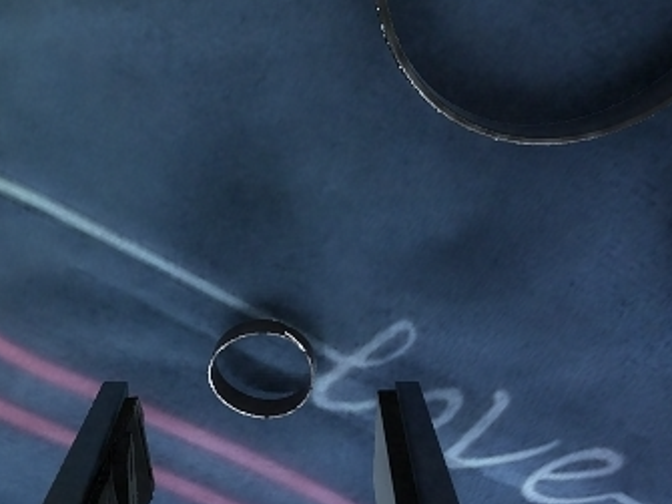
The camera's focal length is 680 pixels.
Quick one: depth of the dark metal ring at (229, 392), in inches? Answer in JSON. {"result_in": 5.3}
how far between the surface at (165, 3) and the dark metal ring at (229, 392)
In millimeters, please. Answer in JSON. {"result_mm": 74}
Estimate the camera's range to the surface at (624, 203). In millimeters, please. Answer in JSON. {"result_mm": 123}
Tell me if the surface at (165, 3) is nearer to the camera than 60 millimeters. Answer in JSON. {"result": false}
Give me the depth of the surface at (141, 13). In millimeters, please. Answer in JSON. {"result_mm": 102}
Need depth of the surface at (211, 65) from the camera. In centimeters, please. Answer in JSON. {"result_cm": 10.7}
